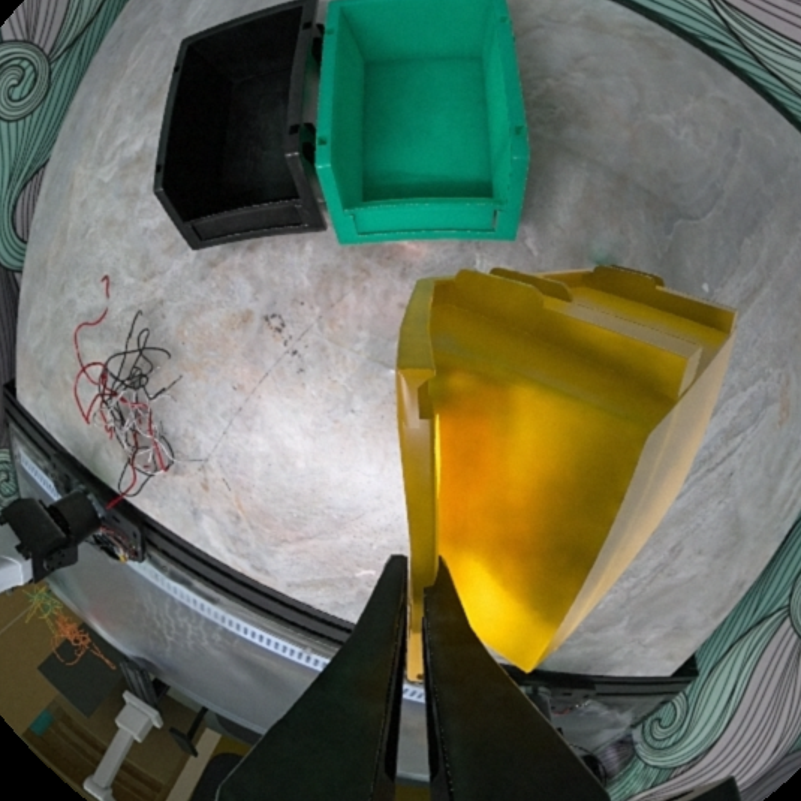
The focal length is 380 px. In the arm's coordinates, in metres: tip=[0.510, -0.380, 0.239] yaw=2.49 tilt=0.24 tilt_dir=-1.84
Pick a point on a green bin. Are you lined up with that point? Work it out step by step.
Green bin: at (440, 122)
Where the gripper would land: (441, 393)
Error right in the image ≈ -0.005 m
Error up in the image ≈ 0.211 m
Image right, in the arm's axes = (cos(yaw), sin(yaw)) = (cos(2.49), sin(2.49)) = (-0.795, 0.606)
Image up, in the arm's axes = (-sin(yaw), cos(yaw)) = (-0.606, -0.795)
Move = error right · image right + error up · image up = -0.005 · (-0.795, 0.606) + 0.211 · (-0.606, -0.795) = (-0.124, -0.171) m
Target = tip + move = (0.510, -0.380) + (-0.124, -0.171) = (0.386, -0.551) m
Length of the move = √((-0.124)² + (-0.171)²) = 0.211 m
Lined up (within 0.02 m)? 0.211 ≥ 0.02, so no
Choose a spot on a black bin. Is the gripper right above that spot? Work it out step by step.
Black bin: at (258, 162)
Where the gripper would land: (441, 393)
Error right in the image ≈ -0.157 m
Error up in the image ≈ 0.189 m
Image right, in the arm's axes = (cos(yaw), sin(yaw)) = (cos(2.49), sin(2.49)) = (-0.795, 0.606)
Image up, in the arm's axes = (-sin(yaw), cos(yaw)) = (-0.606, -0.795)
Move = error right · image right + error up · image up = -0.157 · (-0.795, 0.606) + 0.189 · (-0.606, -0.795) = (0.010, -0.245) m
Target = tip + move = (0.510, -0.380) + (0.010, -0.245) = (0.520, -0.625) m
Length of the move = √(0.010² + (-0.245)²) = 0.245 m
Lined up (within 0.02 m)? 0.245 ≥ 0.02, so no
